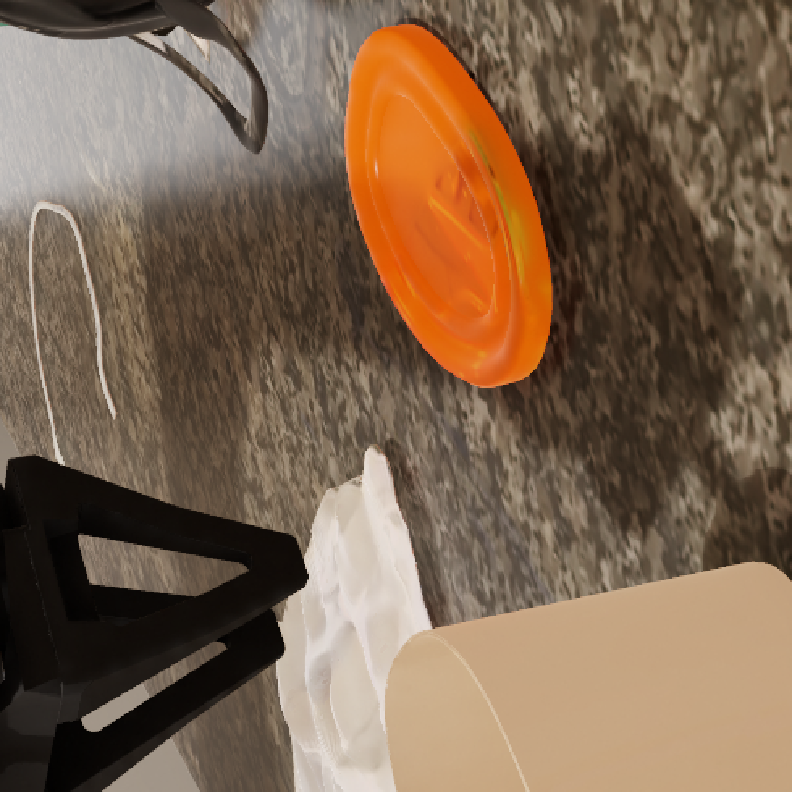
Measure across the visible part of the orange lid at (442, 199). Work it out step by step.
Physical size ≈ 12.3 cm
Opposite edges: (385, 27), (504, 384)
Size in the image = sqrt((504 - 385)^2 + (384 - 27)^2) = 376 px
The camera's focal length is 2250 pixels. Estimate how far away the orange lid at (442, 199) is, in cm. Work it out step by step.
Distance from the camera = focal length * physical size / size in the image = 2250 * 12.3 / 376 = 73.6 cm
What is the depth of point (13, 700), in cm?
53.8
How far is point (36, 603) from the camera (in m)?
0.547
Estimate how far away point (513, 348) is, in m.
0.686
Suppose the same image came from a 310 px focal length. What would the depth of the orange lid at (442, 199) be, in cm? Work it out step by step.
Distance from the camera = focal length * physical size / size in the image = 310 * 12.3 / 376 = 10.1 cm
